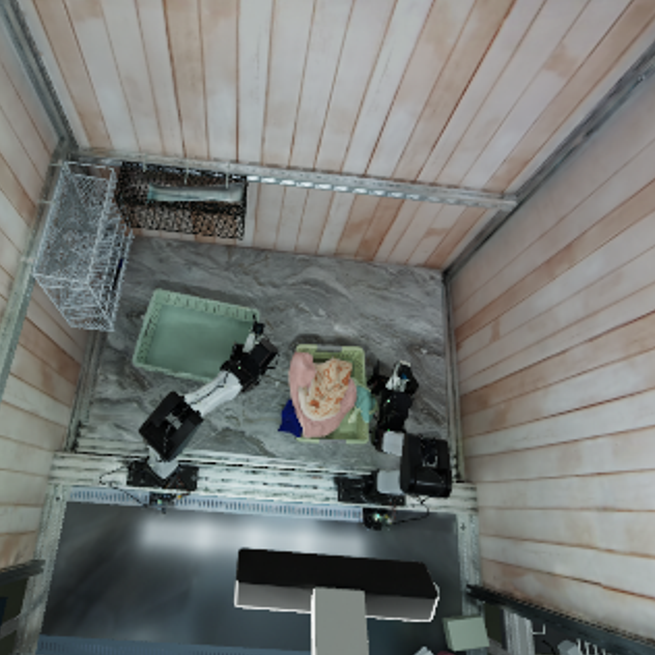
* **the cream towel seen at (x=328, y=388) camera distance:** 125.5 centimeters
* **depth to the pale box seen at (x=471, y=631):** 115.0 centimeters
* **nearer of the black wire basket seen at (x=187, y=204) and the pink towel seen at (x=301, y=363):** the black wire basket
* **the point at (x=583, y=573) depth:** 94.0 centimeters
